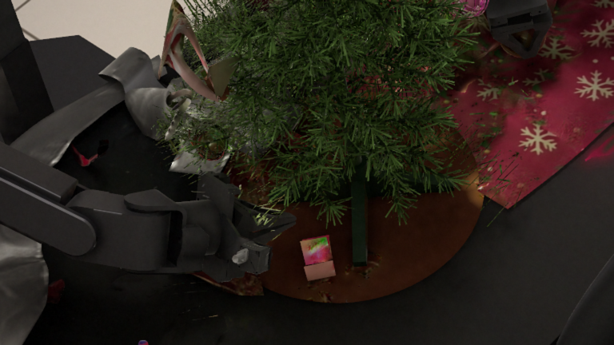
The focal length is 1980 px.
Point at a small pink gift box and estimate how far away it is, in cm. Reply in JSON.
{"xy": [315, 251], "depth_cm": 205.6}
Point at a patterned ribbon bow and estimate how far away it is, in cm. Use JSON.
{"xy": [173, 57], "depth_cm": 192.1}
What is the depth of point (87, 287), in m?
2.12
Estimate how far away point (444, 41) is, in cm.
192.9
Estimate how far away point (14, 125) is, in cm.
272.4
